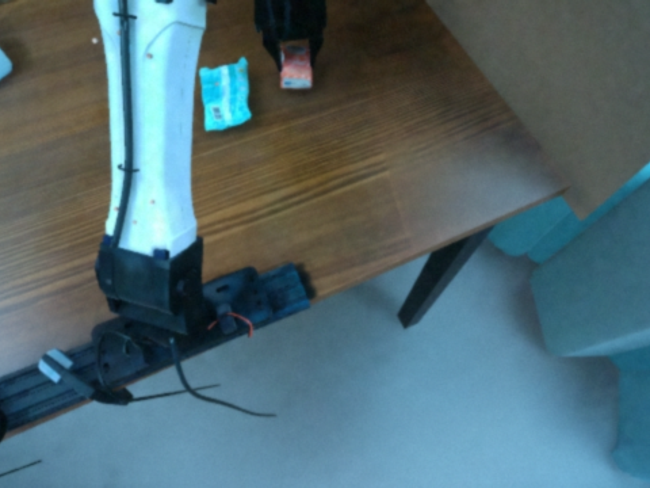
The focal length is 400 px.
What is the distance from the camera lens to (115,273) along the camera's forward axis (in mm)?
347

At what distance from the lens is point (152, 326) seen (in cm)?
39.5

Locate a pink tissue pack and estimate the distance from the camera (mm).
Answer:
(294, 63), 643 mm

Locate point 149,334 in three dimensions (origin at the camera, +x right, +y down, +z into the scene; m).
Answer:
(-0.174, 0.089, 0.397)

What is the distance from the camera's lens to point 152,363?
44.2cm

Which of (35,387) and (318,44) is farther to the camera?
(318,44)

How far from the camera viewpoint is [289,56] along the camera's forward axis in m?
0.65

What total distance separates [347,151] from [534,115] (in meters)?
0.28

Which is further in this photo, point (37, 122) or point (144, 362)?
point (37, 122)

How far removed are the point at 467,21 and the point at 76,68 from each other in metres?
0.67

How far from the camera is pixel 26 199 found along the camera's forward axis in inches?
23.20

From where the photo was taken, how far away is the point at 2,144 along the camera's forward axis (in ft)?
2.08

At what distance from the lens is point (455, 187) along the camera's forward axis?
582mm

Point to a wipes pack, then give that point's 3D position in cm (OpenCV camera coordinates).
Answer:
(218,95), at (-16.8, -23.4, 63.2)

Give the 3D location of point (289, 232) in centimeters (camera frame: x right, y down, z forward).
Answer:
(-5.0, -1.6, 55.8)

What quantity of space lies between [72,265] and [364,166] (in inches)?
17.03

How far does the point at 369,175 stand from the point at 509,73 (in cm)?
26.7

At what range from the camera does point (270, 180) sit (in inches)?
23.37

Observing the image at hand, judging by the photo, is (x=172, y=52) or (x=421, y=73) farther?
(x=421, y=73)
